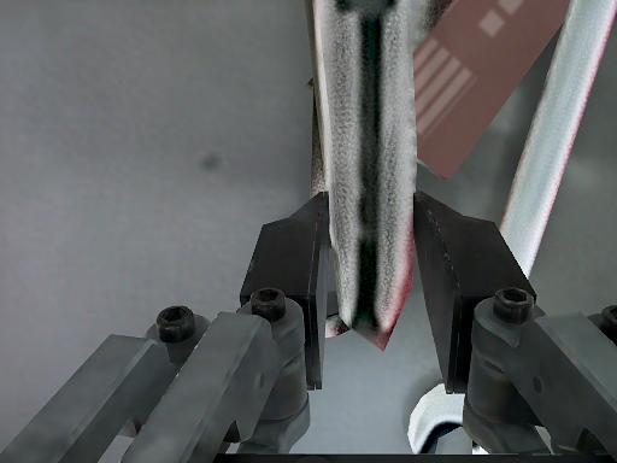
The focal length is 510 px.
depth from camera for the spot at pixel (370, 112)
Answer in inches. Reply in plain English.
Depth: 4.9 inches.

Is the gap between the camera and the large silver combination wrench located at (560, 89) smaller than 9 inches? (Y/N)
Y.

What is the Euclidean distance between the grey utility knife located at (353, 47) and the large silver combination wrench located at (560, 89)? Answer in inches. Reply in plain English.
I'd say 2.6 inches.

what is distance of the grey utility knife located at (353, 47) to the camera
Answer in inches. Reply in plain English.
Its depth is about 4.8 inches.

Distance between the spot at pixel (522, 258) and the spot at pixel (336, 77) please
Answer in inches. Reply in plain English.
About 3.1 inches apart.

